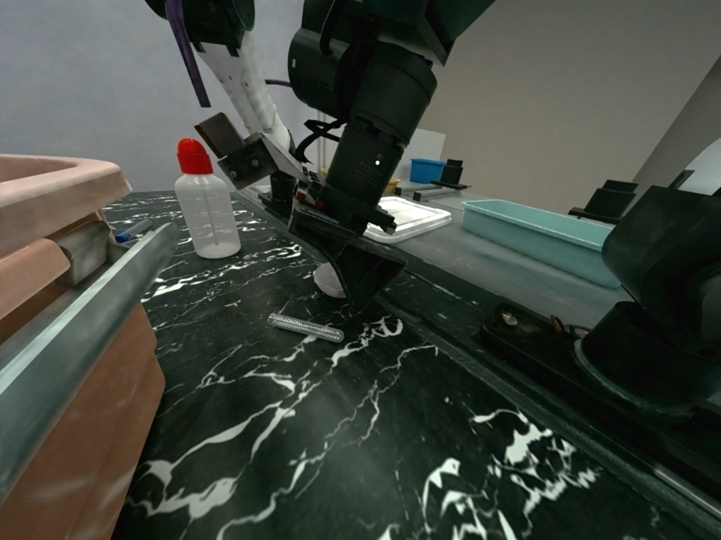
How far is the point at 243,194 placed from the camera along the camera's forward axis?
659 mm

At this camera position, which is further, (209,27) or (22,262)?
(209,27)

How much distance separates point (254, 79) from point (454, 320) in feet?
1.376

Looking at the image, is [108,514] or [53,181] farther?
[108,514]

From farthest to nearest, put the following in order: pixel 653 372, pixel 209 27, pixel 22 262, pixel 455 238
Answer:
pixel 455 238
pixel 209 27
pixel 653 372
pixel 22 262

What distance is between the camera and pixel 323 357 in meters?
0.189

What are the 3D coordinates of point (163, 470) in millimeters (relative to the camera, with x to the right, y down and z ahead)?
(-110, 112, 119)

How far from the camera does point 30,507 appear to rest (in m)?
0.060

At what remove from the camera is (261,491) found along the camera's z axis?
4.53 inches

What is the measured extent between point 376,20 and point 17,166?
0.670 ft

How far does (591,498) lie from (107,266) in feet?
0.895

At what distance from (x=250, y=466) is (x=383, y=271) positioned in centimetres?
16.3

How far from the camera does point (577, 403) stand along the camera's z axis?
0.577 ft

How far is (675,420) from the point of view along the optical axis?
0.144 m

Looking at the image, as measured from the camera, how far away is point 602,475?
135mm

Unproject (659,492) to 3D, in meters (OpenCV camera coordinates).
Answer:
(0.194, 0.145, 0.138)

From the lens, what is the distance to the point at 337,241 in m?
0.157
